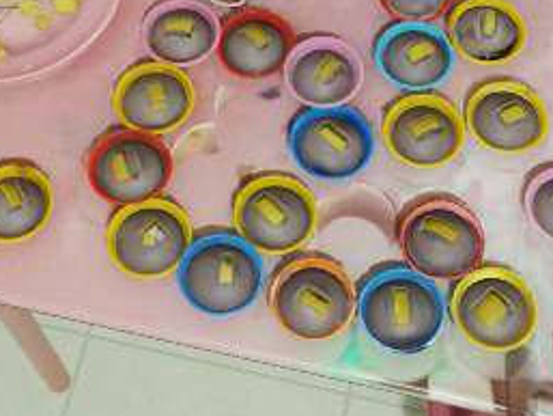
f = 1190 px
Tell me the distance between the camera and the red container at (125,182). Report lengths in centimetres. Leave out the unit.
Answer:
109.0
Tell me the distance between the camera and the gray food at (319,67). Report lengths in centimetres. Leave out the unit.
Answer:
113.1
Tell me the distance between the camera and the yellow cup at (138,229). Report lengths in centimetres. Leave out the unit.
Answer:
107.2
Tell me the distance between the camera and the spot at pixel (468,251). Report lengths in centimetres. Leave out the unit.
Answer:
107.2
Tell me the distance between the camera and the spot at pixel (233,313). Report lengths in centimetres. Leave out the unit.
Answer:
105.0
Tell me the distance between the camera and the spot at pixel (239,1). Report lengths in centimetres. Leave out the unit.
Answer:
118.3
